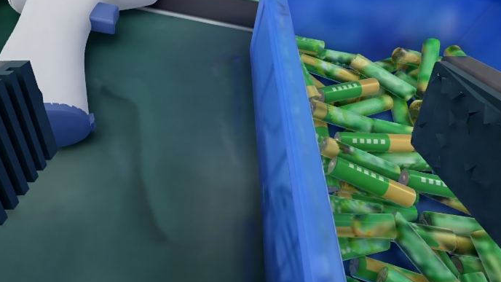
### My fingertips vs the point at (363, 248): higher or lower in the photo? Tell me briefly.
The fingertips are higher in the photo.

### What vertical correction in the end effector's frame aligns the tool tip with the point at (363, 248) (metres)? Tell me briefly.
It's 0.087 meters down.

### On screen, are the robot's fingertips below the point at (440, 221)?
No.

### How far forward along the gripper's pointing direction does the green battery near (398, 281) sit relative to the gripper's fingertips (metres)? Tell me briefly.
It's 0.016 meters.

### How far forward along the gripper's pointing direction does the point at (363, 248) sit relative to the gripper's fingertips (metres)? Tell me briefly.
It's 0.029 meters.

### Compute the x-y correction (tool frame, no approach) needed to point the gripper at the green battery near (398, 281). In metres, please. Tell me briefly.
You'd go 0.070 meters right and 0.092 meters down.

